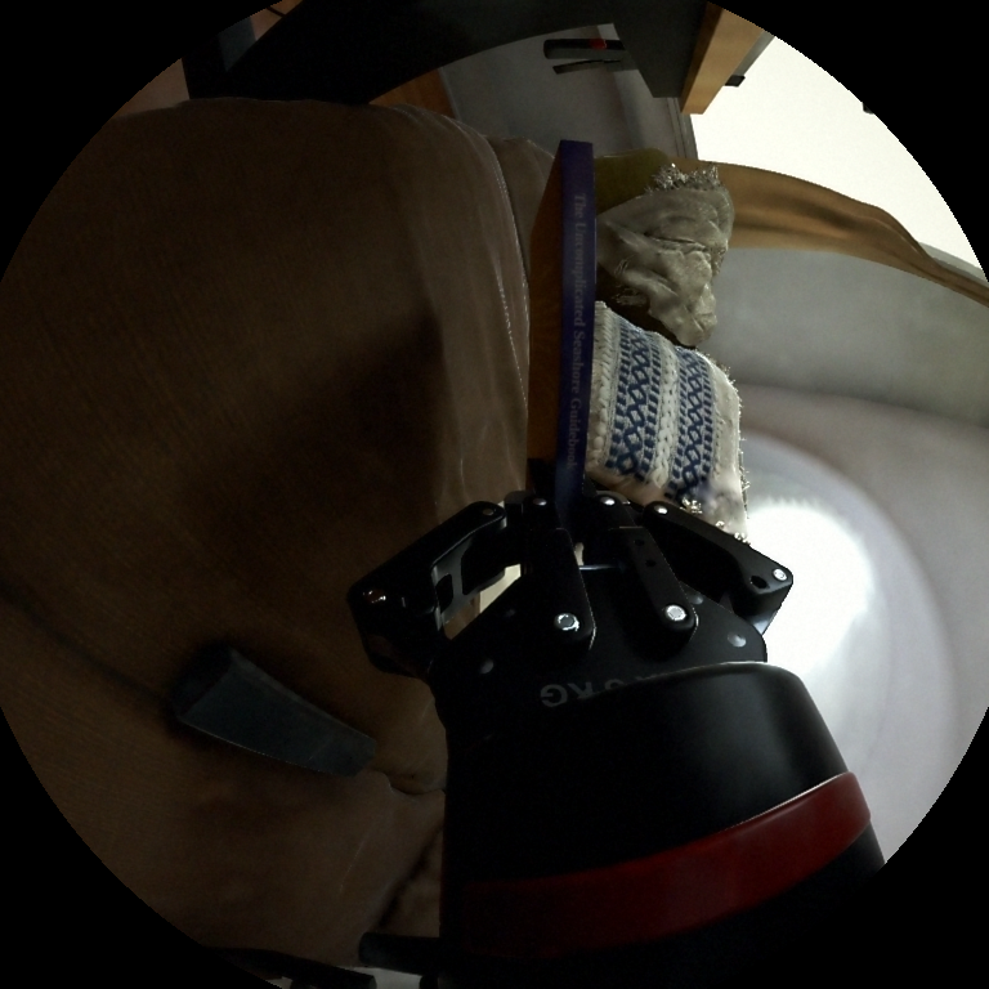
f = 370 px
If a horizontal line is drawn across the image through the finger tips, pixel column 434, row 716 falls below it.
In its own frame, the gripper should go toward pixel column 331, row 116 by 11.4 cm to the left and 19.9 cm up.
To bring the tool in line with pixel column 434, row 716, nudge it left.
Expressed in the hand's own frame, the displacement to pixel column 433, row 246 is 6.7 cm to the left, 12.0 cm up and 11.3 cm forward.
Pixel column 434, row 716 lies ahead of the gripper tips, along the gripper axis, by 2.6 cm.
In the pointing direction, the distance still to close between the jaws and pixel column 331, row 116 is 4.3 cm.
